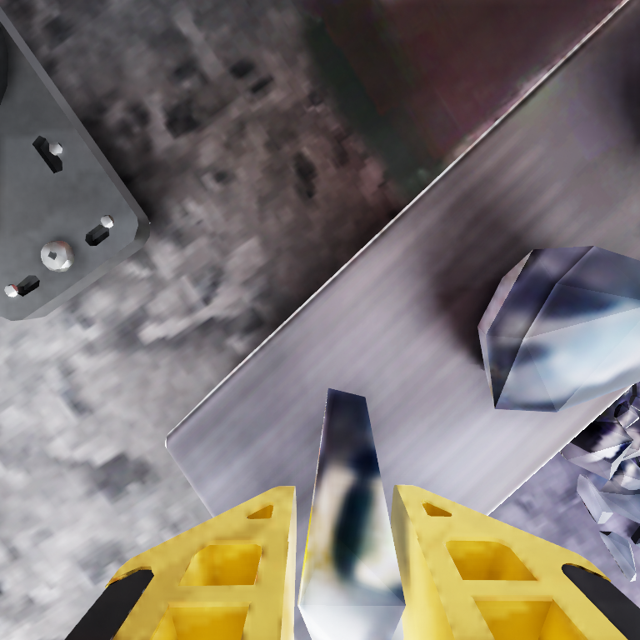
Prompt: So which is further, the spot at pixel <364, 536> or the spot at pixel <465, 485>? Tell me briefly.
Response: Probably the spot at pixel <465, 485>.

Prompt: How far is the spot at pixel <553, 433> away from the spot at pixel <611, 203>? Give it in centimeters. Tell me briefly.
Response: They're about 6.4 cm apart.

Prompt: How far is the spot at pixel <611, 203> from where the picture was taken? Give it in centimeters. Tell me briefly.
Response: Its depth is about 9.6 cm.

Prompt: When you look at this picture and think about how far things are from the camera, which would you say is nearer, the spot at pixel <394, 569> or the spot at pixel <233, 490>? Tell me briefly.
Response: The spot at pixel <394, 569> is closer to the camera.

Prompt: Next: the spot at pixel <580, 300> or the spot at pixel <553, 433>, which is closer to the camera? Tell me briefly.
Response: It's the spot at pixel <580, 300>.

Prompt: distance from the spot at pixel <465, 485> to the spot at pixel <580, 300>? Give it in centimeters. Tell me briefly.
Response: Around 6.0 cm, point to point.

